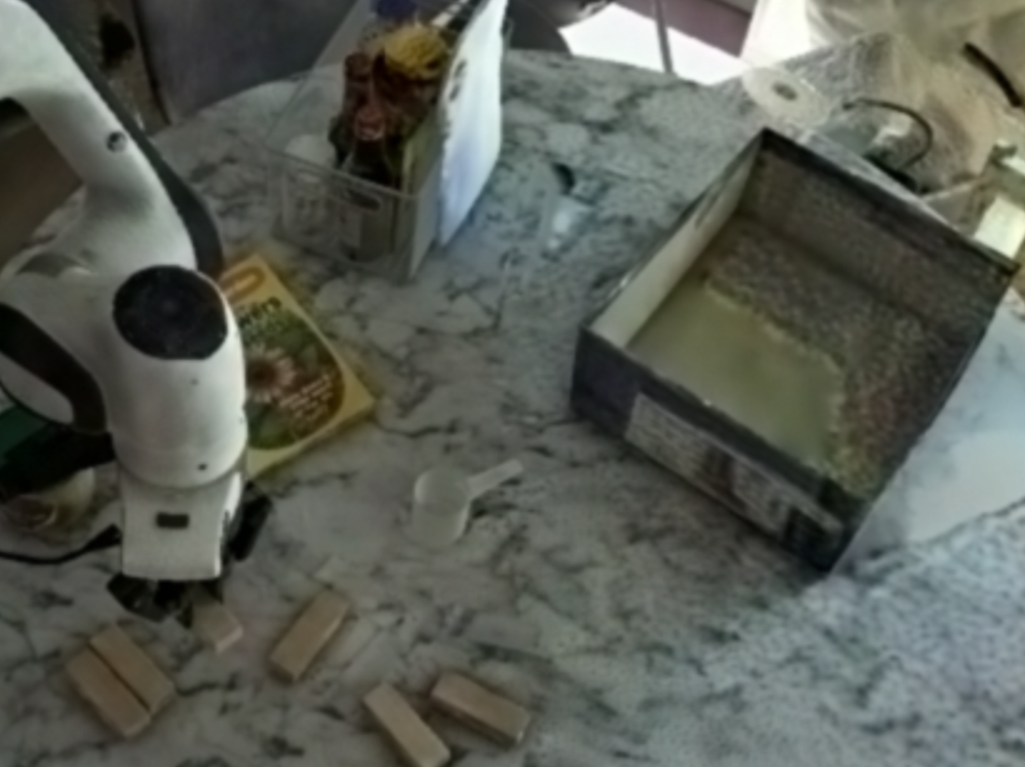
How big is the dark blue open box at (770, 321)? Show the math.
True size: about 29.8 cm
Endpoints: (652, 246), (932, 425)
Size in the image = sqrt((932 - 652)^2 + (425 - 246)^2) = 332 px
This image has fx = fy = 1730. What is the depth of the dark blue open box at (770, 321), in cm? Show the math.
Depth = focal length * true size / size in the image = 1730 * 29.8 / 332 = 155.3 cm
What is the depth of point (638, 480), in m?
1.474
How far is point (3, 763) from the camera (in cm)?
127.8
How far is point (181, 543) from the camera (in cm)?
110.4
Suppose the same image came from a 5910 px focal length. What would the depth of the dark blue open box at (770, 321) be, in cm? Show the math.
Depth = focal length * true size / size in the image = 5910 * 29.8 / 332 = 530.5 cm
